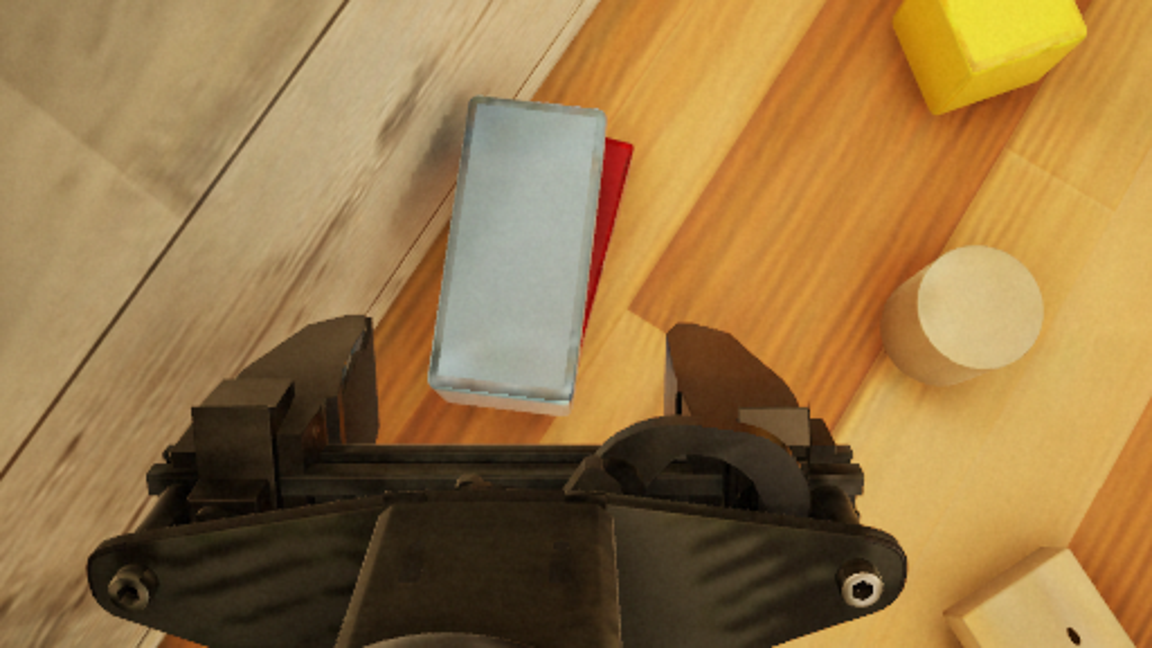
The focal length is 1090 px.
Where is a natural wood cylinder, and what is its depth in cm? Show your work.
Location: (952, 300)
Edge pixels: (894, 364), (1030, 274)
Apparent span = √((1030 - 894)² + (364 - 274)²) = 163 px
Physical span ≈ 3.8 cm
Distance from the camera = focal length × physical span / apparent span = 1090 × 3.8 / 163 = 25.4 cm
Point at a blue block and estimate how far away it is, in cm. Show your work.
Location: (529, 289)
Edge pixels: (498, 409), (536, 101)
Apparent span = √((536 - 498)² + (409 - 101)²) = 310 px
Physical span ≈ 6.1 cm
Distance from the camera = focal length × physical span / apparent span = 1090 × 6.1 / 310 = 21.4 cm
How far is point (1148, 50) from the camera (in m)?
0.282
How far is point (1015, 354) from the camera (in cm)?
23.8
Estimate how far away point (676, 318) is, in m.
0.269
